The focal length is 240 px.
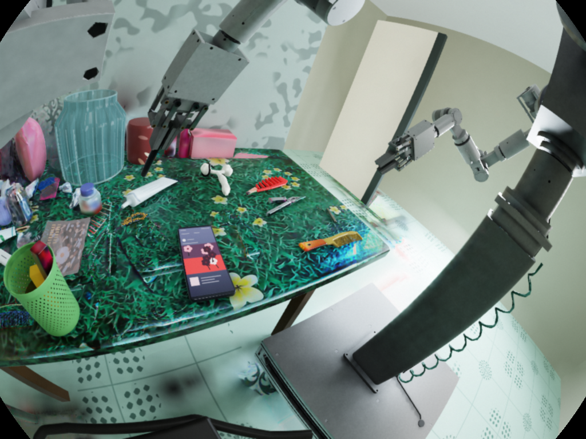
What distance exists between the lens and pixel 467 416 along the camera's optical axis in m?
0.802

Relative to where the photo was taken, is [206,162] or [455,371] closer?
[206,162]

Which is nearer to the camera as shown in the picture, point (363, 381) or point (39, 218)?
point (39, 218)

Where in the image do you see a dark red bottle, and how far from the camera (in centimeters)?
(182,154), 64.5 centimeters

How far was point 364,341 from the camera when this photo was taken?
2.303 ft

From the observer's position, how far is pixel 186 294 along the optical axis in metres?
0.327

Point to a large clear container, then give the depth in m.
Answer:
[89, 146], 0.368 m

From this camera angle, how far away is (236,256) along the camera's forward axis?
425 mm

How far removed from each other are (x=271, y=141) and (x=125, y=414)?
1.262 m

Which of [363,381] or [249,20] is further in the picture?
[363,381]

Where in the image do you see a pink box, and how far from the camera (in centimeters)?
(220, 142), 69.3 centimeters

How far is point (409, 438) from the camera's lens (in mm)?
432

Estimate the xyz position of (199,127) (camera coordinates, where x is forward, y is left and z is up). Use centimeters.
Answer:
(70.3, 31.1, 30.6)

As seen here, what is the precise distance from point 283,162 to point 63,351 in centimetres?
82.9

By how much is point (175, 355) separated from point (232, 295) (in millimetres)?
774

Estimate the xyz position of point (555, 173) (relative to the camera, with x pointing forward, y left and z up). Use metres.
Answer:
(0.220, -0.459, 0.080)

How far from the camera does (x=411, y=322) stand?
479 mm

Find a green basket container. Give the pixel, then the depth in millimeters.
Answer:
(63, 319), 178 millimeters

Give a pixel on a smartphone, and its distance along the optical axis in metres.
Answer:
(204, 283), 0.344 metres

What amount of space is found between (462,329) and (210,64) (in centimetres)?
66.1

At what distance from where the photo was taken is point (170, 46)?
47.4 centimetres

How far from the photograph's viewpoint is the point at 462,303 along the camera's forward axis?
1.242ft
